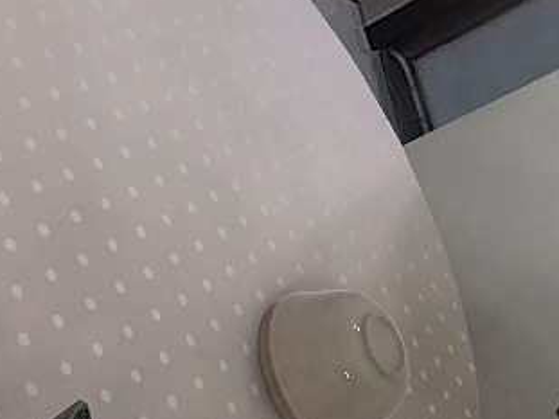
The distance between the lens and the pinkish-grey bowl at (346, 360) is 0.920 meters.
The spot at pixel (376, 344) lies at roughly 0.946 meters from the camera.
Along the camera's viewing axis, the spot at pixel (33, 24) is 0.893 meters out.
Checking the spot at pixel (78, 387) against the spot at pixel (275, 115), the one with less depth is the spot at pixel (78, 387).
The spot at pixel (304, 270) and the pinkish-grey bowl at (346, 360) sit about 0.139 meters from each other.
